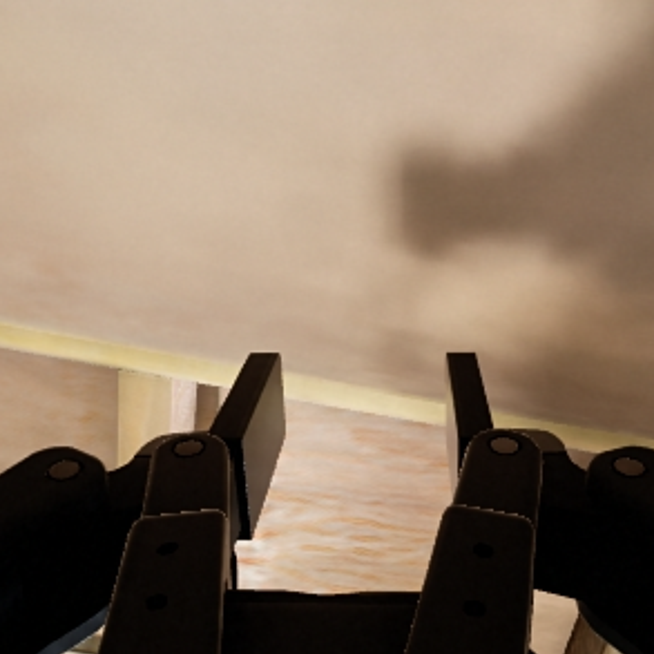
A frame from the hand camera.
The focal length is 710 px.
[request] I need to know: is point 547,416 over 500 mm from the camera? Return a boolean.
[reply] False
[request] Could you estimate how far point 483,474 is from the camera?
[reply] Its depth is about 106 mm.
[request] Is point 382,282 nearer than 100 mm to the camera or not? Return a boolean.
[reply] False
[request] Which of point 561,458 or point 568,291 is the shorter distance from the camera?
[reply] Point 561,458 is closer to the camera.
[request] What distance is point 501,289 from the camera at?
[reply] About 251 mm.
[request] How far away from the viewer does point 367,262 sit?
[reply] About 252 mm from the camera.
[request] Estimate the true distance between point 483,474 and point 382,282.
[reply] Close to 154 mm.
